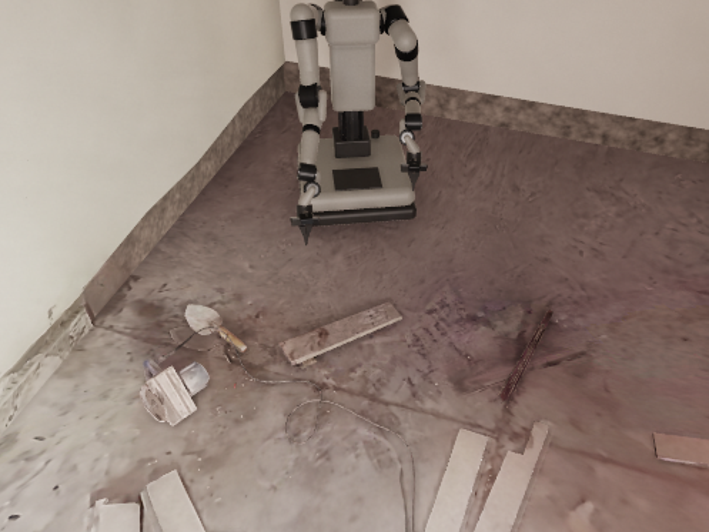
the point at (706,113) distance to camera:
3.0 m.
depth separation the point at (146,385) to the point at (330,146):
0.9 m.
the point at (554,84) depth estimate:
3.2 m.
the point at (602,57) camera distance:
3.0 m.
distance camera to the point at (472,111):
3.5 m.
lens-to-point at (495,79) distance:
3.3 m.
